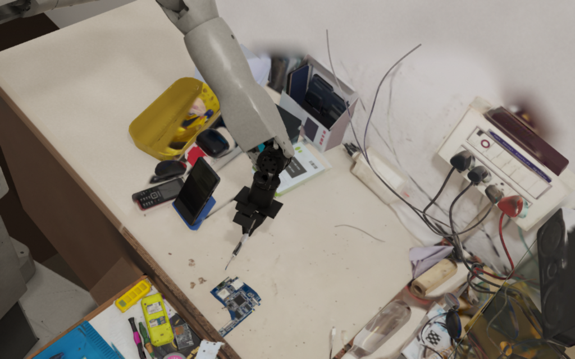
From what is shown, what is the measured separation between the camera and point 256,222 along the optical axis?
1.275 meters

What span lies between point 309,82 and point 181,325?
756mm

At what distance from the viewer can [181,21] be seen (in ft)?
3.806

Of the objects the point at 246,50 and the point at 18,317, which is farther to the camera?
the point at 246,50

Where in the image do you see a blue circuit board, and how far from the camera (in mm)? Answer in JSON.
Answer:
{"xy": [242, 304], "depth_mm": 1264}

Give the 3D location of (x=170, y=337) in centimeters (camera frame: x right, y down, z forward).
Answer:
(-24.8, 33.5, 118.0)

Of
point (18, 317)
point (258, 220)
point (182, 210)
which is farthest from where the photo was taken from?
point (18, 317)

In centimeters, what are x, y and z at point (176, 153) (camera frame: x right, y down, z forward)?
(-28.6, -6.7, 142.9)

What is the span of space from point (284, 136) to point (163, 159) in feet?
1.316

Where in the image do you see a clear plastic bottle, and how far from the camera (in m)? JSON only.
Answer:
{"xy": [386, 318], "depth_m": 1.246}

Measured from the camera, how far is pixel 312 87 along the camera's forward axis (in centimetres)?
155.8

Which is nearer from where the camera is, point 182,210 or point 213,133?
point 182,210

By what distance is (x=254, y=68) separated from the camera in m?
1.668

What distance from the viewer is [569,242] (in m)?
1.070

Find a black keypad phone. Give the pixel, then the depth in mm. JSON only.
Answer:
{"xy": [151, 194], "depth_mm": 1384}

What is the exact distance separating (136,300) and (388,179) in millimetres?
700

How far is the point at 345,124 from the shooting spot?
60.50 inches

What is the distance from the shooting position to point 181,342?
1.189 metres

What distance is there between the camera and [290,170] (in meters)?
1.491

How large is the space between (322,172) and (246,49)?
1.573 feet
